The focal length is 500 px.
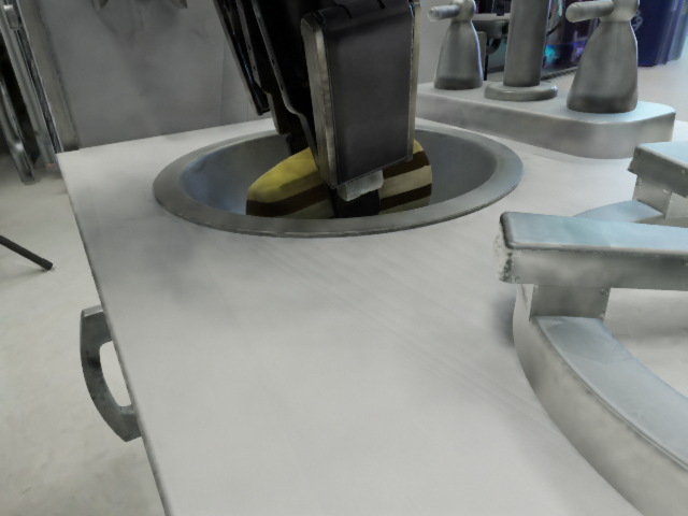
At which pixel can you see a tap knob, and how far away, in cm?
(615, 48), 22.3 cm

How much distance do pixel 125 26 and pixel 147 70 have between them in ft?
0.08

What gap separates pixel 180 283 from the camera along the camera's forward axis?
0.14m

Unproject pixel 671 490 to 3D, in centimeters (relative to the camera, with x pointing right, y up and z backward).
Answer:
(4.4, -3.1, -6.8)

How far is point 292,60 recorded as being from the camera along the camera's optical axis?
0.613 ft

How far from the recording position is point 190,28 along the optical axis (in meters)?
0.30

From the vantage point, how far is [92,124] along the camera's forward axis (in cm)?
28.9

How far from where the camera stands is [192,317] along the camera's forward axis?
0.411ft

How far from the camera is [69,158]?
272mm

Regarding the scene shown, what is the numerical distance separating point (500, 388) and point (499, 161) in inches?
5.67

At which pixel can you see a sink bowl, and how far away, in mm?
[219,181], 267 mm

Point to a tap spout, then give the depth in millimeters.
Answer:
(522, 45), 263 millimeters

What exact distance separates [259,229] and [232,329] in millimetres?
54

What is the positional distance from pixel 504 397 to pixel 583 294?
0.02 metres

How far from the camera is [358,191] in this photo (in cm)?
20.0

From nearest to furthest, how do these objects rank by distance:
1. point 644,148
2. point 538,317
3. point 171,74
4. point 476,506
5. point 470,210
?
point 476,506 < point 538,317 < point 644,148 < point 470,210 < point 171,74

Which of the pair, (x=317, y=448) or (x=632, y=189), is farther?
(x=632, y=189)

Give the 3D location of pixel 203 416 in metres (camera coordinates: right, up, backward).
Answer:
(-0.026, -0.030, -0.095)

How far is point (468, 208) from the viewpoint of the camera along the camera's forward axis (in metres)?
0.17

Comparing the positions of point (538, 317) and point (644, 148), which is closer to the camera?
point (538, 317)
